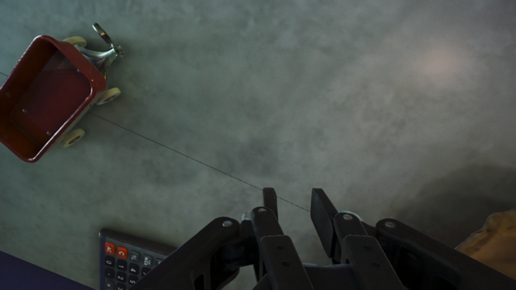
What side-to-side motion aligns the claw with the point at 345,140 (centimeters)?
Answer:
5.1 cm right.
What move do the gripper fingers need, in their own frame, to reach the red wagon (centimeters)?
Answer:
19.3 cm left, then 6.8 cm up, then 4.6 cm forward.
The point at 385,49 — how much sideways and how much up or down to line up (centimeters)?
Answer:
7.1 cm right, then 10.3 cm up.
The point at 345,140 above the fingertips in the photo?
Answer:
Yes.
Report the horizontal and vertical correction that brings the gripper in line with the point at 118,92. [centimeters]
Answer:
13.6 cm left, then 7.2 cm up.
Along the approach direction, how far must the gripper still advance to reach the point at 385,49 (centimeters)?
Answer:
3.5 cm.
